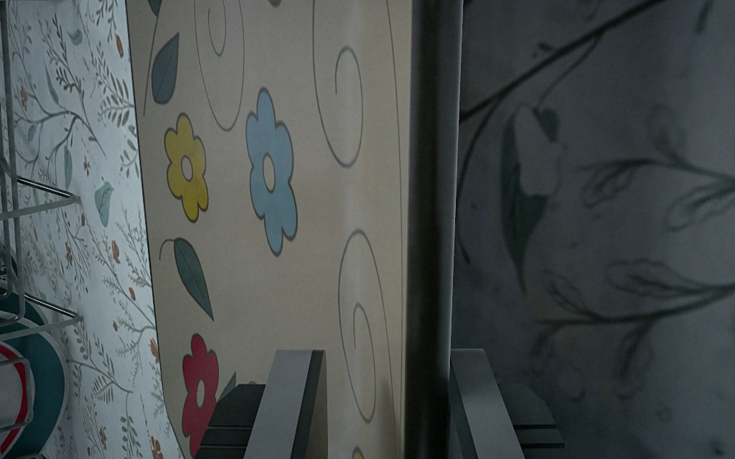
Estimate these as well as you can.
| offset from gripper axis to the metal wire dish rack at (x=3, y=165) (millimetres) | left: 201; down: 34 |
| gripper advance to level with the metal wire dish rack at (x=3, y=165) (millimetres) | 313 |
